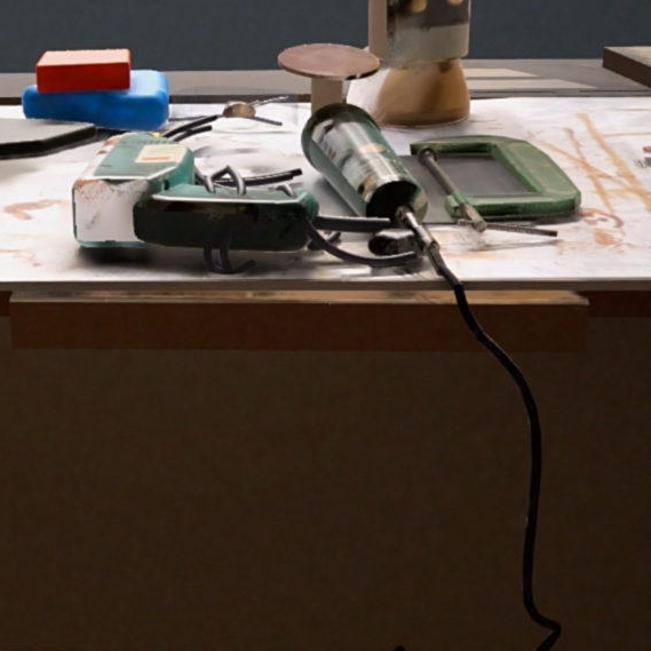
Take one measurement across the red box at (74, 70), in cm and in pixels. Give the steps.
Actual size: about 9.8 cm
Edge pixels: (35, 72), (130, 69)
Size in the image = sqrt((130 - 35)^2 + (72 - 69)^2) = 95 px
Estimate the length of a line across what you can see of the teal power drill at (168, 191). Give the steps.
Actual size: about 19.4 cm
Edge pixels: (72, 188), (314, 196)
Size in the image = sqrt((314 - 72)^2 + (196 - 188)^2) = 242 px
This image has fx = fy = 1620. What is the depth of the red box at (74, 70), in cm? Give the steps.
Depth = focal length * actual size / size in the image = 1620 * 9.8 / 95 = 167.1 cm
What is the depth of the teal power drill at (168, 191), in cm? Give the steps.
Depth = focal length * actual size / size in the image = 1620 * 19.4 / 242 = 129.9 cm
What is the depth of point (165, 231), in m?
1.291
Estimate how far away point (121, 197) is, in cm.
130.4
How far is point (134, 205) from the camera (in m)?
1.303
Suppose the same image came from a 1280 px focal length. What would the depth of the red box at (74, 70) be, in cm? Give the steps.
Depth = focal length * actual size / size in the image = 1280 * 9.8 / 95 = 132.0 cm
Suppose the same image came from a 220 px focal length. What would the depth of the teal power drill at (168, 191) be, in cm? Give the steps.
Depth = focal length * actual size / size in the image = 220 * 19.4 / 242 = 17.6 cm
